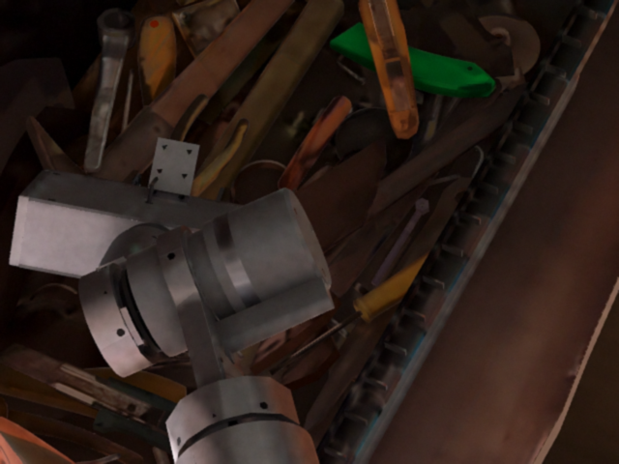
Let me know the depth of the spot at (81, 346).
(A) 1905 mm
(B) 415 mm
(C) 1146 mm
(D) 689 mm
=> (C) 1146 mm
Let me know the depth of the yellow handled pliers seen at (224, 159).
(A) 1190 mm
(B) 547 mm
=> (A) 1190 mm
Let me know the depth of the reddish brown flat blade seen at (339, 194).
(A) 1161 mm
(B) 1971 mm
=> (A) 1161 mm
Let me know the depth of the orange utility knife seen at (373, 19).
(A) 2548 mm
(B) 5215 mm
(C) 608 mm
(D) 1245 mm
=> (D) 1245 mm
Let me know the depth of the spot at (474, 312).
(A) 1158 mm
(B) 1993 mm
=> (A) 1158 mm
